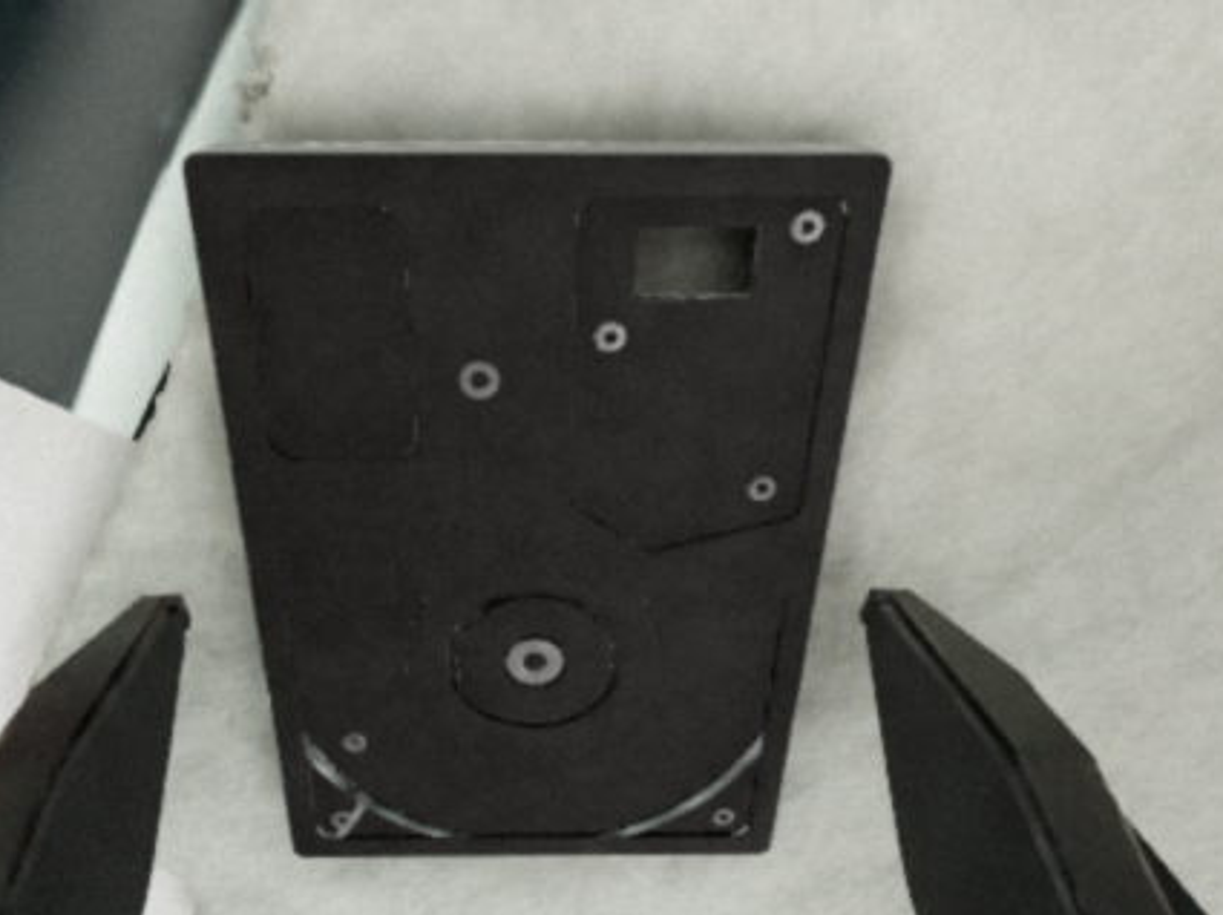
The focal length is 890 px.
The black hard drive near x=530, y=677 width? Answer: approx. 6.9 centimeters
